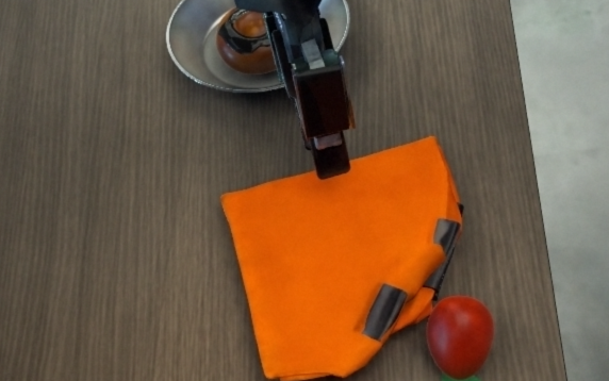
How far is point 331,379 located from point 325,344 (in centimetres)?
2.2

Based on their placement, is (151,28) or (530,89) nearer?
(151,28)

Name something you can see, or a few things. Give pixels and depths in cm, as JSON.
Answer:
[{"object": "red tomato", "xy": [466, 325], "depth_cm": 89.0}, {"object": "orange cloth", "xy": [347, 284], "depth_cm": 94.3}]

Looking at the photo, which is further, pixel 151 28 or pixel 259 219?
pixel 151 28

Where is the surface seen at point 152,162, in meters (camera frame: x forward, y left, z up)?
(1.052, 0.108, 0.020)

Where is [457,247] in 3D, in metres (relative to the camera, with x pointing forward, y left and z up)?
(0.974, -0.099, -0.037)

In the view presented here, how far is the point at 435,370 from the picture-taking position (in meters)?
0.92

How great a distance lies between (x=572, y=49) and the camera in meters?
2.05

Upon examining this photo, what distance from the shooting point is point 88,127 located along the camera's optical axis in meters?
1.08

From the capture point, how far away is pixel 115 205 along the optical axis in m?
1.03

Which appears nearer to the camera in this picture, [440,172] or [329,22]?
[440,172]

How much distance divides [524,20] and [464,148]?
1103 mm

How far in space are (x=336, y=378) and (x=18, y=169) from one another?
297mm

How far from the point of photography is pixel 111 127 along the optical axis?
107.8 cm

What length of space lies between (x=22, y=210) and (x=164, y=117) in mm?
124

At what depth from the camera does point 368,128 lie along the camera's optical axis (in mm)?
1049

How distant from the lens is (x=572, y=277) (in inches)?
71.17

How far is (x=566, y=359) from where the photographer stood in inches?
68.16
